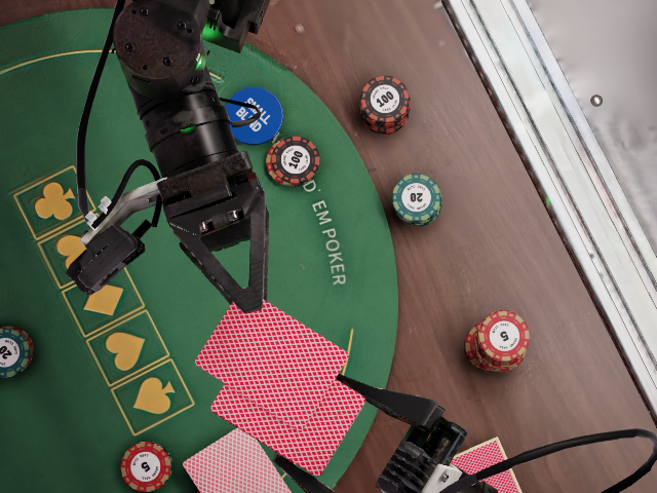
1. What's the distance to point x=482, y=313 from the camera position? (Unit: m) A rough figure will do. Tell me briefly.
I'd say 1.4 m.
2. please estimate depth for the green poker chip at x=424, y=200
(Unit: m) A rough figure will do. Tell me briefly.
Approximately 1.4 m.
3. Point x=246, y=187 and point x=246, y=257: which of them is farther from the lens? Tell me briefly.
Point x=246, y=257, by depth.
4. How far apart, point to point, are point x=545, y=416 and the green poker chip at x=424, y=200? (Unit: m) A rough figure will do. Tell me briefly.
Roughly 0.2 m in a straight line.
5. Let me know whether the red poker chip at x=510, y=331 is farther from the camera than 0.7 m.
yes
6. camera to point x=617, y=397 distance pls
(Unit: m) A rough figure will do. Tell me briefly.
Its depth is about 1.4 m.
